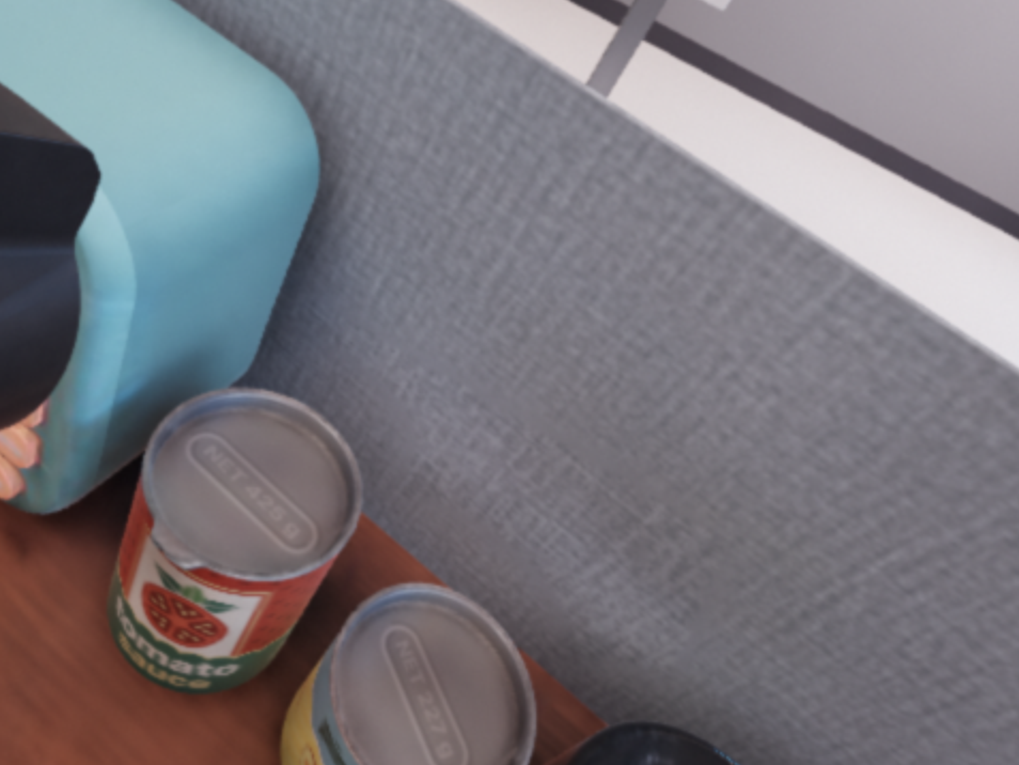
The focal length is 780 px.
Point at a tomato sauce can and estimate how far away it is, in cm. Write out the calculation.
Position in the image: (157, 646)
Opposite edges: (111, 578), (279, 649)
Size in the image = √((279 − 111)² + (649 − 578)²) = 182 px
Physical size ≈ 5.9 cm
Depth = focal length × physical size / size in the image = 780 × 5.9 / 182 = 25.3 cm
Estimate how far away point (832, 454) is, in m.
0.22
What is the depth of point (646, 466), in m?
0.26
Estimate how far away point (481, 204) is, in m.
0.25
